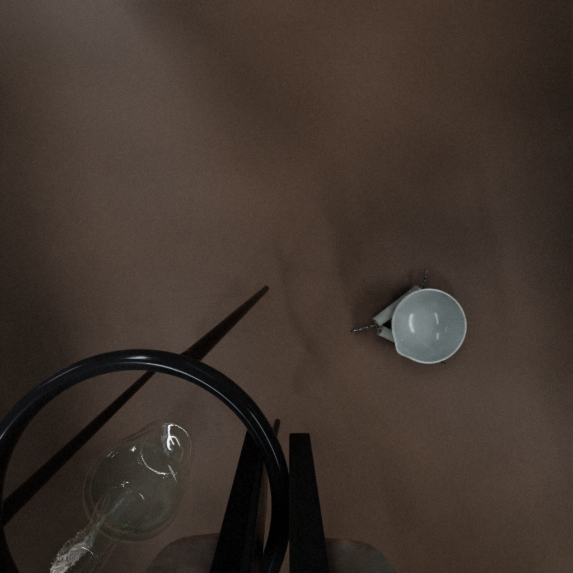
How wide do my fingers need to spread to hold the white bowl @ (x=433, y=339)?
7 centimeters

Which one is farther, camera-wise: the white bowl @ (x=433, y=339) or the black tripod @ (x=74, y=375)?
the white bowl

The white clay triangle @ (x=383, y=332) is how far from the camera?
20 centimeters

